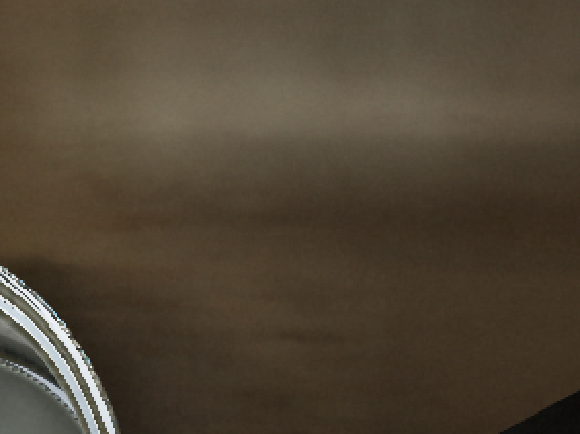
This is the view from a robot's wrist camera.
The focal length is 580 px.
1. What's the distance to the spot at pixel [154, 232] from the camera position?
The distance between the lens and the spot at pixel [154, 232] is 11.0 cm.
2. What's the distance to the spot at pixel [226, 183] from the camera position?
The distance between the lens and the spot at pixel [226, 183] is 11.5 cm.
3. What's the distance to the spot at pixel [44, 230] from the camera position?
The distance between the lens and the spot at pixel [44, 230] is 11.1 cm.
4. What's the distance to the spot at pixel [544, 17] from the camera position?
The distance between the lens and the spot at pixel [544, 17] is 13.1 cm.
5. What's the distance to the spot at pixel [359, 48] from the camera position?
The distance between the lens and the spot at pixel [359, 48] is 13.0 cm.
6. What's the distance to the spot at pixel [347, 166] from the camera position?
The distance between the lens and the spot at pixel [347, 166] is 11.5 cm.
